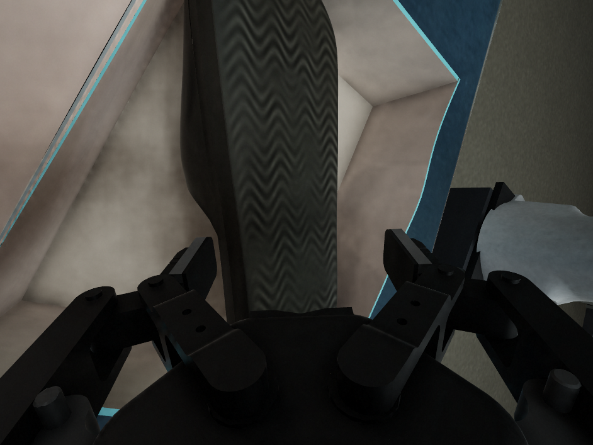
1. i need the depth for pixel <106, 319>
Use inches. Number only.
4
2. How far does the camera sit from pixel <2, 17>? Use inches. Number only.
3
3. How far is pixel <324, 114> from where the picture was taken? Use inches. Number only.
8
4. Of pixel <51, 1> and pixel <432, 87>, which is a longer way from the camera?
pixel <432, 87>
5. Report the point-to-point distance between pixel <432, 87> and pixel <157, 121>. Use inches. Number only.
9
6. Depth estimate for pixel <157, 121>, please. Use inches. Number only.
9
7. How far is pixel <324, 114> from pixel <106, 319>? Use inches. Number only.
7
